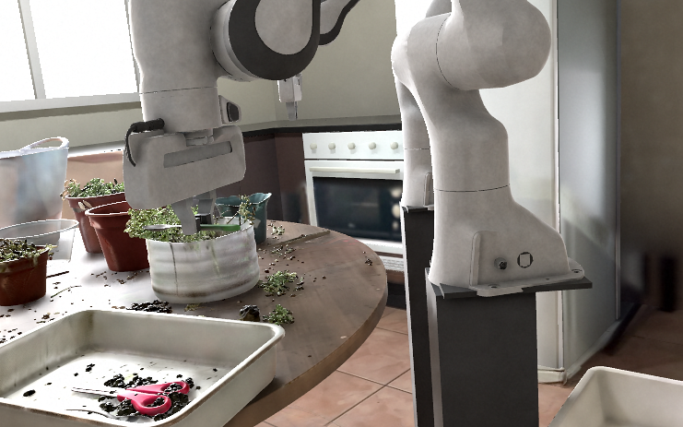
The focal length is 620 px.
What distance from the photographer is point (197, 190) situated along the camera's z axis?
718 mm

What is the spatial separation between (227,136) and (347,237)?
0.528 m

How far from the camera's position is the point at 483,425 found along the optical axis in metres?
0.914

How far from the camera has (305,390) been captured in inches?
26.31

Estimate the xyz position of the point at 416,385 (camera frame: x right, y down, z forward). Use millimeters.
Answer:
(188, 433, 1561)

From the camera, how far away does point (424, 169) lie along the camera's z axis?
1464 mm

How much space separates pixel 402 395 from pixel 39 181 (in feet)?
4.581

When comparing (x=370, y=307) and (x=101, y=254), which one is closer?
(x=370, y=307)

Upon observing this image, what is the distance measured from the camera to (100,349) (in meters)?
0.759

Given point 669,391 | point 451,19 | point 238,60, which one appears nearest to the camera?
point 238,60

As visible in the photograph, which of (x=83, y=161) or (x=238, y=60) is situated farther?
(x=83, y=161)

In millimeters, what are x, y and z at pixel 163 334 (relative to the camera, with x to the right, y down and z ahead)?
(-208, 141, 722)

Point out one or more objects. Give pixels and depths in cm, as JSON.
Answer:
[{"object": "terracotta pot", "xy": [8, 276], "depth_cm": 96.8}, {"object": "pink handled scissors", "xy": [142, 397], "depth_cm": 61.6}]

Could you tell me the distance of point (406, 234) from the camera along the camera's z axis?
1.485 meters

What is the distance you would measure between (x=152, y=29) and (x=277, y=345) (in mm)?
386

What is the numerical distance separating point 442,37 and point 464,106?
108 mm

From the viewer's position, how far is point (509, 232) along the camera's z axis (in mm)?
864

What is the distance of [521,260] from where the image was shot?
875mm
